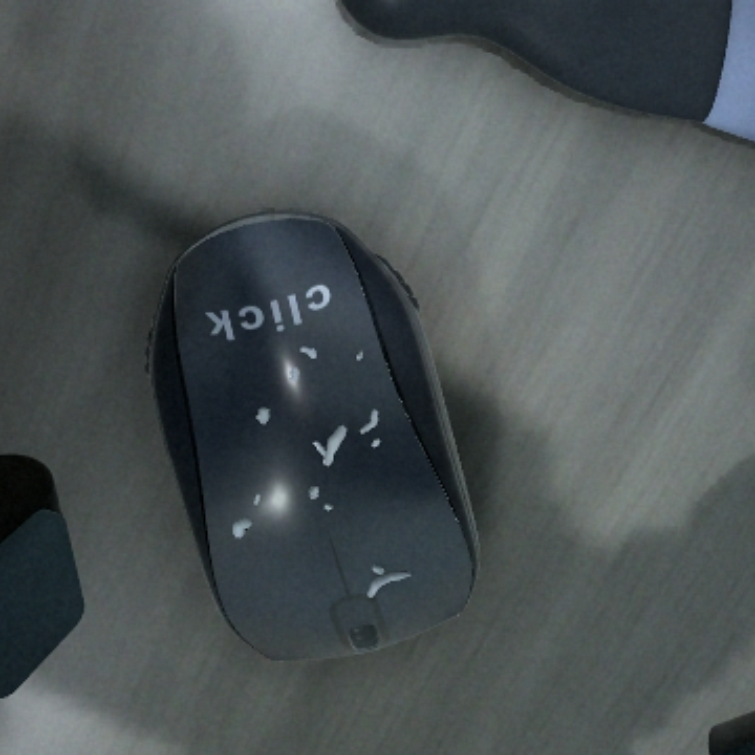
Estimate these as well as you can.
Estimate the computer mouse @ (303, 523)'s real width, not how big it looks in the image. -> About 0.050 m.
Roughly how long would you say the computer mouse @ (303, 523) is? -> About 0.091 m.
